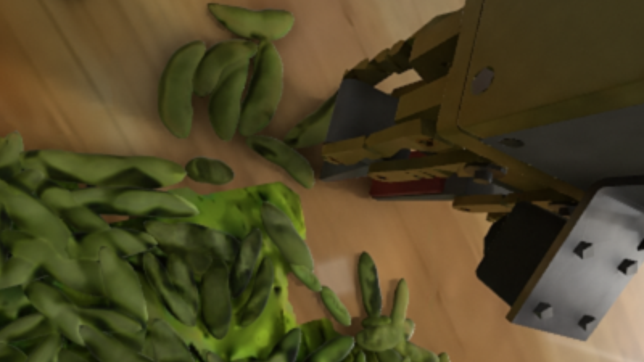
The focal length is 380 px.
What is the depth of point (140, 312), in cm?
14.5
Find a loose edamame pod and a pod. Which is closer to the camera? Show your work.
Loose edamame pod: at (185, 57), depth ≈ 17.2 cm
Pod: at (169, 346), depth ≈ 14.5 cm
Compare the depths: 14.5 < 17.2
Closer to the camera: pod
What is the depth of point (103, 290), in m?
0.146
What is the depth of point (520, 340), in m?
0.259
